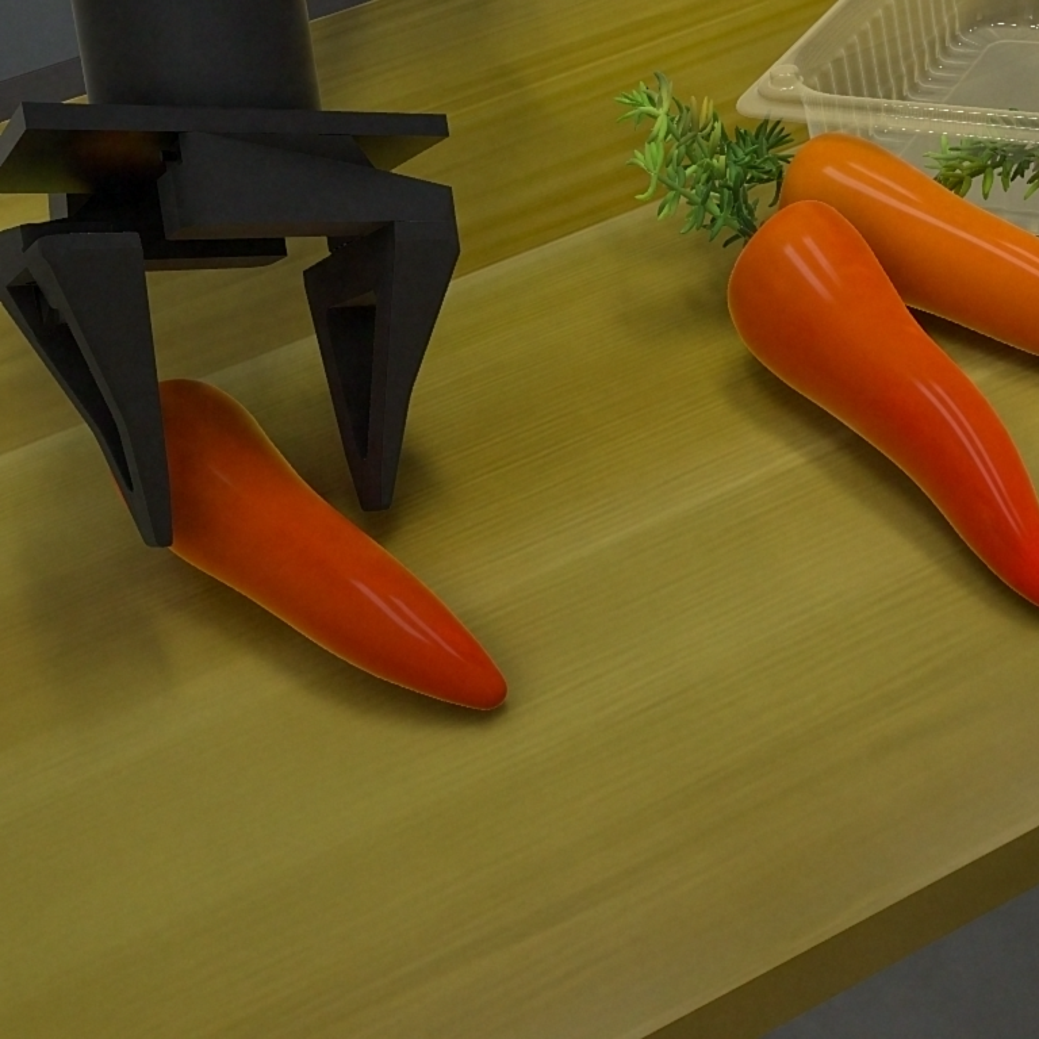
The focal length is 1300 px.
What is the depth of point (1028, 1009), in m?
0.994
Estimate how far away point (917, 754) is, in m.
0.286
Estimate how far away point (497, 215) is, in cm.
49.8
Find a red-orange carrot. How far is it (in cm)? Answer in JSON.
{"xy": [817, 318], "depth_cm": 35.2}
